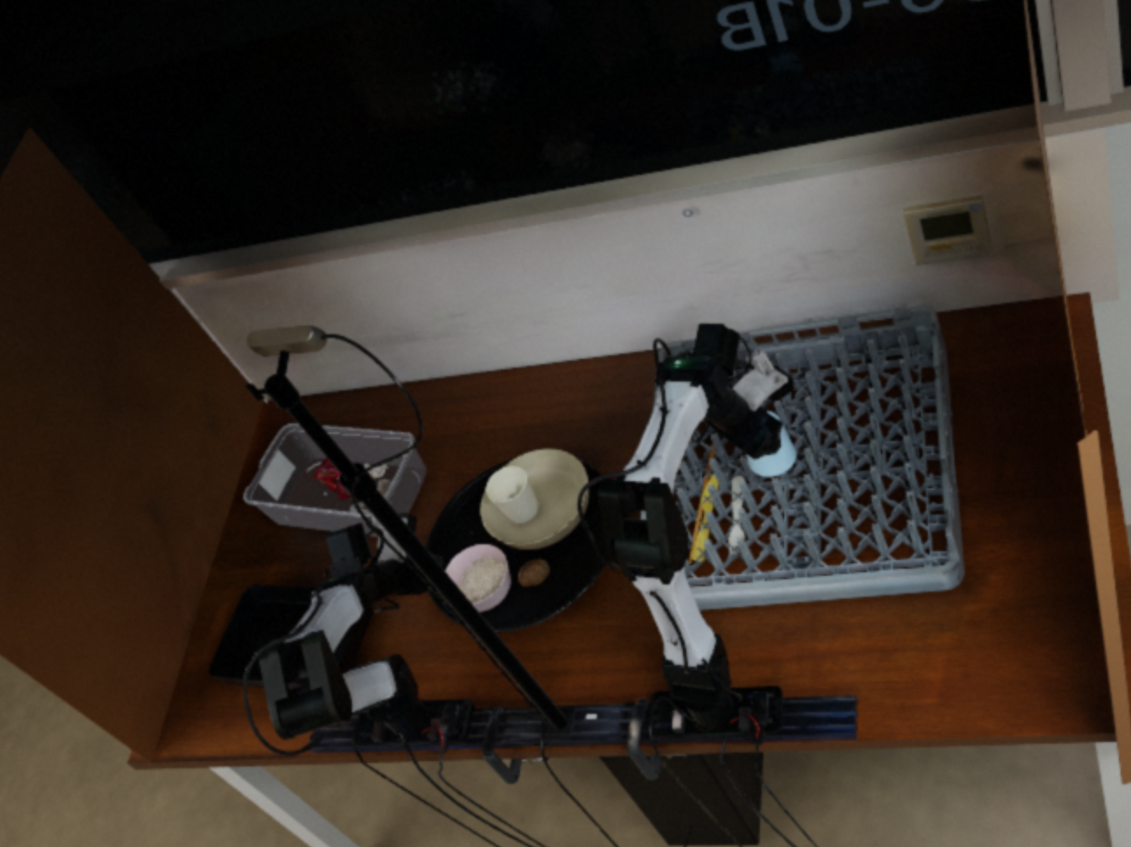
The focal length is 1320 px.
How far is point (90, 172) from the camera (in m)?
2.409
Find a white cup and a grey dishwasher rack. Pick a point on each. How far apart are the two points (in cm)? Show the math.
White cup: pixel (515, 503), depth ≈ 228.2 cm
Grey dishwasher rack: pixel (802, 352), depth ≈ 233.3 cm
Difference across the image ≈ 56.6 cm
Depth difference = 233.3 − 228.2 = 5.1 cm
Total distance = √(difference across the image² + depth difference²) = √(56.6² + 5.1²) = 56.8 cm
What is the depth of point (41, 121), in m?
2.326
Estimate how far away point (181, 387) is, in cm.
254.9
